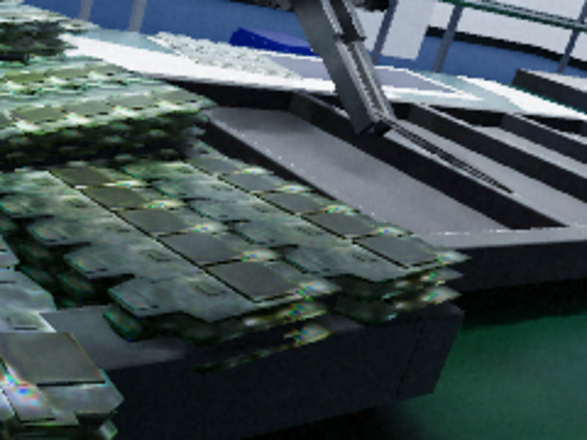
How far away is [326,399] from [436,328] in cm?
4.0

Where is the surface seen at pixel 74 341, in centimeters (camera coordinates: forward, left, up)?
(15.9, 4.5, -2.5)

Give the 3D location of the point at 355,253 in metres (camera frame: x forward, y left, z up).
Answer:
(0.226, -0.016, -0.009)

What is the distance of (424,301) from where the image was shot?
0.759 ft

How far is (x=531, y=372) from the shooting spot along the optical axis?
12.17 inches

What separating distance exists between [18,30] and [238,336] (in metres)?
0.257

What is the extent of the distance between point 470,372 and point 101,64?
0.206 m

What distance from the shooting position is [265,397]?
194mm

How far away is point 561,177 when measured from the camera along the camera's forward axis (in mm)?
526

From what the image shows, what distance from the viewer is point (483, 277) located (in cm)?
33.6

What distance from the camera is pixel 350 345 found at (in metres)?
0.208

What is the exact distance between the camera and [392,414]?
0.821ft

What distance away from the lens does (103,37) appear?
627mm

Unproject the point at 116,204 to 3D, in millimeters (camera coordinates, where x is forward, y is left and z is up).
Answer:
(225, 52, 5)

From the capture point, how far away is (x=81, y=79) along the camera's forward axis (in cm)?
32.8

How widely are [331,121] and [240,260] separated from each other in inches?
11.87
